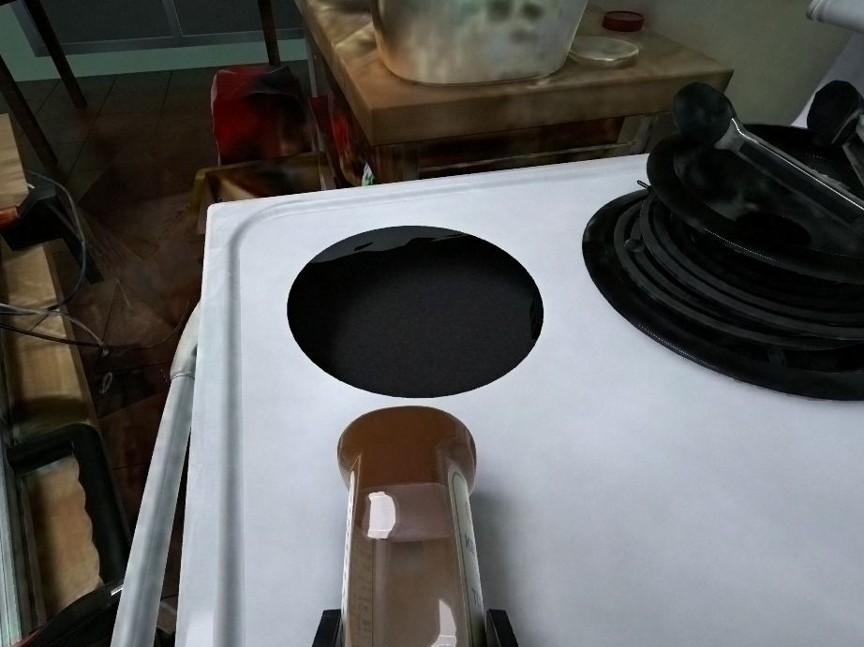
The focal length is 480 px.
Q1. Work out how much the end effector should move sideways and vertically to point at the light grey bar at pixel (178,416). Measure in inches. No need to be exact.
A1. 7 inches left; 2 inches up

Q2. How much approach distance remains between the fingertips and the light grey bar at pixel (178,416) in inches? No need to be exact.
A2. 7 inches

